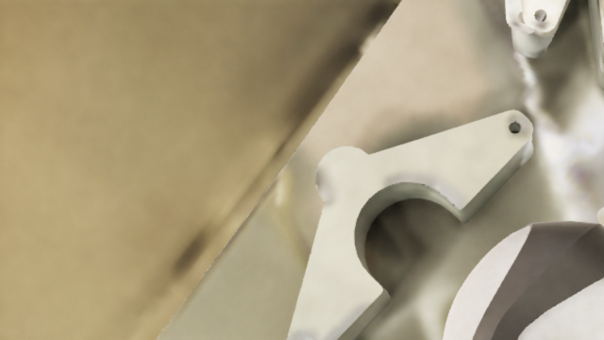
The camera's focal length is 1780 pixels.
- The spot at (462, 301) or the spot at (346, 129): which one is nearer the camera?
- the spot at (462, 301)
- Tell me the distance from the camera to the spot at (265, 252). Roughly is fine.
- 1.13 m
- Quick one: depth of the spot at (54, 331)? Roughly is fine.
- 1.96 m
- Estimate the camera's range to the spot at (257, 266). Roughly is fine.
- 1.13 m
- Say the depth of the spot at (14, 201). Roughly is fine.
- 1.97 m
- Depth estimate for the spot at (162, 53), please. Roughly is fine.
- 1.98 m
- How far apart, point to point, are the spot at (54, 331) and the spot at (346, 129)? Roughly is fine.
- 0.90 m
